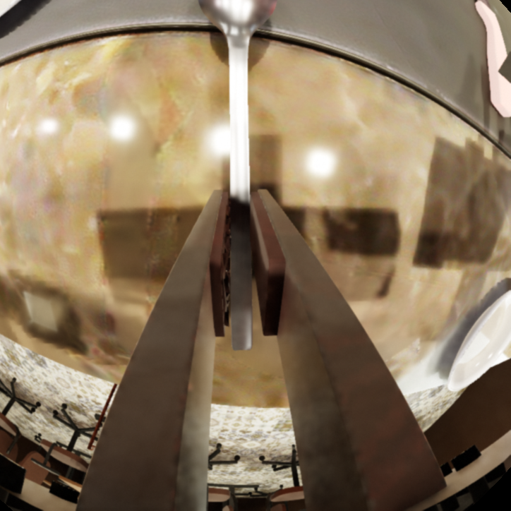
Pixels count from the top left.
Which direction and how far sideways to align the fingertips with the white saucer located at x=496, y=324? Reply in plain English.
Seen from the wrist camera, the white saucer located at x=496, y=324 is offset from the fingertips by 306 millimetres right.
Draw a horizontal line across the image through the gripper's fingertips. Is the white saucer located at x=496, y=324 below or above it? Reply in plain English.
In the image, the white saucer located at x=496, y=324 is below the gripper's fingertips.
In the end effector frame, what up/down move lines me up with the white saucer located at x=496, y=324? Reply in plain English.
In the end effector frame, the vertical misalignment between the approach axis and the white saucer located at x=496, y=324 is 127 millimetres down.
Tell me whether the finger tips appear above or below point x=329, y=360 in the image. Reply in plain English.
The finger tips appear above point x=329, y=360 in the image.
